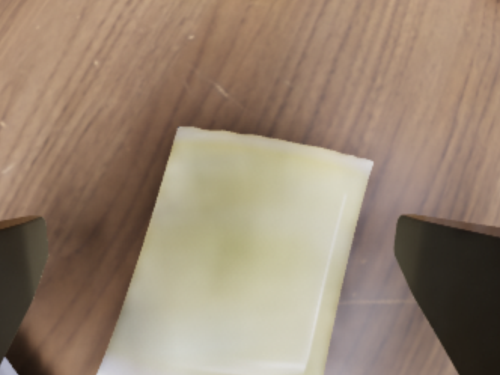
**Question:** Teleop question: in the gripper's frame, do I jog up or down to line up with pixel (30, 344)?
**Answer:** down

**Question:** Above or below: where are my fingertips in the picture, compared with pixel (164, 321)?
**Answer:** above

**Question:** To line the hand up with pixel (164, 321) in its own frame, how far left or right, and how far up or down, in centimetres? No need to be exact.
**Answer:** 2 to the left; 4 down

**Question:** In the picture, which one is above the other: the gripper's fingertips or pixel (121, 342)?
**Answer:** the gripper's fingertips

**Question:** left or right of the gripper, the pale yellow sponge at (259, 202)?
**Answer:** right

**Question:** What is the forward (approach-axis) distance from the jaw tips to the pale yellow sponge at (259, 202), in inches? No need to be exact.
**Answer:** 2

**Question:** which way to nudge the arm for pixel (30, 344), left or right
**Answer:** left

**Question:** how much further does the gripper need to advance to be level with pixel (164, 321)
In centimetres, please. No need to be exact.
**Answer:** 4

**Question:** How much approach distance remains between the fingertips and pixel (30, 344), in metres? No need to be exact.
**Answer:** 0.05

